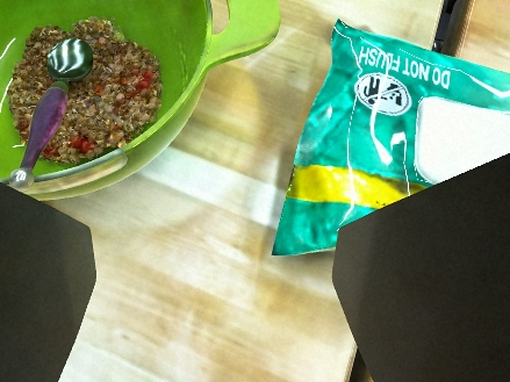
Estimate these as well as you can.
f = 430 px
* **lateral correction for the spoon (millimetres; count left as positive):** 84
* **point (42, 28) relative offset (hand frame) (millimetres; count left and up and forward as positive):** [123, 1, 263]
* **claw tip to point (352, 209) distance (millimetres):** 178
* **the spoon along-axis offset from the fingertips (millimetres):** 147
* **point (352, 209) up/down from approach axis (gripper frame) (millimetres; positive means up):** -78
